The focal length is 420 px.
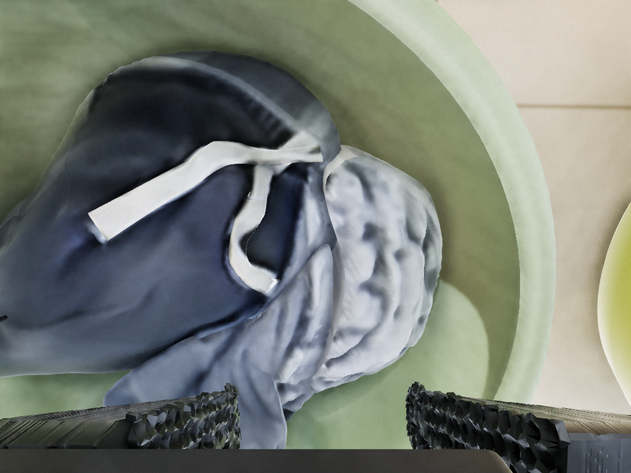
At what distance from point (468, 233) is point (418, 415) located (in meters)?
0.15

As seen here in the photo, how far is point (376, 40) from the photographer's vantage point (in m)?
0.18

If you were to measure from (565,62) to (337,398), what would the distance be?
0.30 meters

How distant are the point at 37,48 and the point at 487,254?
26.9 cm

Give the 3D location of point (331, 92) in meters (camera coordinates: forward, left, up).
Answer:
(0.284, -0.011, 0.098)

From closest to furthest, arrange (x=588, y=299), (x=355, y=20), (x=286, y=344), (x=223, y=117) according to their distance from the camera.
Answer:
(x=355, y=20), (x=223, y=117), (x=286, y=344), (x=588, y=299)

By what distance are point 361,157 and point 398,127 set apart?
0.03 meters

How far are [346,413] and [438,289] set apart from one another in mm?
120

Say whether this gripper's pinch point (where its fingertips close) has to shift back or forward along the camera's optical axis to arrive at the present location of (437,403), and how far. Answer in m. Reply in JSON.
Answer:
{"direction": "back", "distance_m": 0.028}

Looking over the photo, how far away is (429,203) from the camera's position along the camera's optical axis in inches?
9.64

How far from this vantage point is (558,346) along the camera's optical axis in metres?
0.37

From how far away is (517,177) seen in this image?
169mm

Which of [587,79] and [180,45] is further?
[587,79]

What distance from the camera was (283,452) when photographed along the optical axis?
51 millimetres

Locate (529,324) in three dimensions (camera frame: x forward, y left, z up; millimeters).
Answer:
(197, -101, -41)

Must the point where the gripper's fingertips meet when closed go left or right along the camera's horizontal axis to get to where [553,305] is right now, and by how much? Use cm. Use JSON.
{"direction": "right", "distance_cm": 10.5}

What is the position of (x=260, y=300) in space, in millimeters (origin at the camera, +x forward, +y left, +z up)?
(269, 35, -41)

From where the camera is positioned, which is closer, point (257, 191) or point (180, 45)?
point (257, 191)

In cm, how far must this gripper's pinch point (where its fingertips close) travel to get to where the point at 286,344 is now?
13.8

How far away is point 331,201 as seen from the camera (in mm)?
237

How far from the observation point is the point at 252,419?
9.91 inches

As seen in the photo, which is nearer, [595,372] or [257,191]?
[257,191]

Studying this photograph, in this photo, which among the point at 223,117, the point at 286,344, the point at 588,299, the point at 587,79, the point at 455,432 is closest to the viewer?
the point at 455,432

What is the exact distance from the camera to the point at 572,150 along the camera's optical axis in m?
0.31

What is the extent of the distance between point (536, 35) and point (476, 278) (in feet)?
0.59

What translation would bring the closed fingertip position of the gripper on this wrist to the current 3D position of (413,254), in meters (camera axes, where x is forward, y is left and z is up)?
(0.105, -0.052, 0.044)

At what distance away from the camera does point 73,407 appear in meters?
0.31
